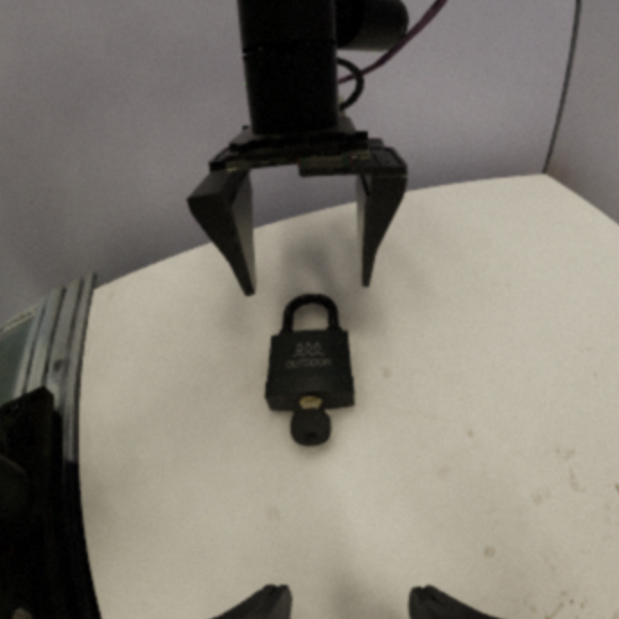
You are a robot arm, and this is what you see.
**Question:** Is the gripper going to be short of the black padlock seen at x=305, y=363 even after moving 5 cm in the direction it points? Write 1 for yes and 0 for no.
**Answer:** 1

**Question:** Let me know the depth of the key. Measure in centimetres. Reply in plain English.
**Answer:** 20.1 cm, roughly.

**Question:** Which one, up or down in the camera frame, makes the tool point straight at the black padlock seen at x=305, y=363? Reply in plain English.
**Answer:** The answer is up.

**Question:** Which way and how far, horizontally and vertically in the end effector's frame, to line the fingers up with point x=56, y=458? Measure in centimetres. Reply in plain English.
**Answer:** The gripper should go 22.9 cm left and 3.6 cm down.

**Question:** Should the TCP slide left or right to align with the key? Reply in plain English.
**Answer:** left

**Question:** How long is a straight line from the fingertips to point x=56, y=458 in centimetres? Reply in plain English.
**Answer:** I'd put it at 24.7 cm.

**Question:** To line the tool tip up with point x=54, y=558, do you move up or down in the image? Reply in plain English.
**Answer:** The answer is down.

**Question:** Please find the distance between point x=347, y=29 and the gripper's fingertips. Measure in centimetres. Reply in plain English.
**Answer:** approx 29.1 cm

